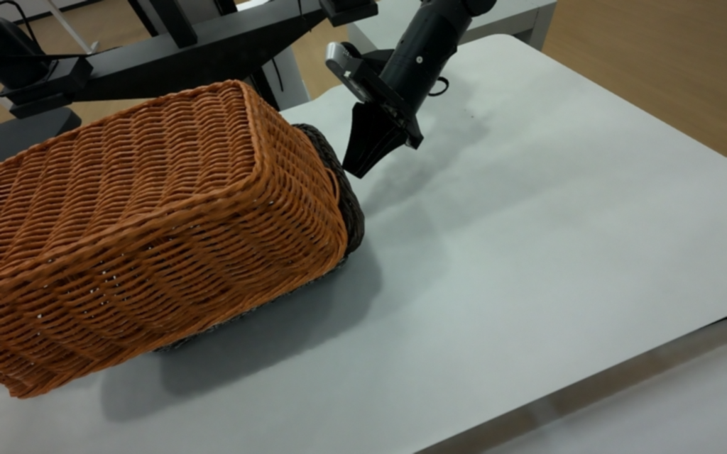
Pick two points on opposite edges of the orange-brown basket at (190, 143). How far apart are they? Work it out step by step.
Actual size ≈ 18.4 cm
Edge pixels: (102, 117), (189, 334)
Size in pixels = sqrt((189 - 102)^2 + (334 - 117)^2) = 234 px
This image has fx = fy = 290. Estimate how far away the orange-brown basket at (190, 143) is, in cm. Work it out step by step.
Depth = focal length * actual size / size in pixels = 290 * 18.4 / 234 = 22.8 cm
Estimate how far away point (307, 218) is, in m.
0.21
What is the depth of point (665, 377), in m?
0.23
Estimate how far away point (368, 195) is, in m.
0.41
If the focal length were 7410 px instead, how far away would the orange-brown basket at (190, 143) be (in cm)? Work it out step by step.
Depth = focal length * actual size / size in pixels = 7410 * 18.4 / 234 = 582.7 cm
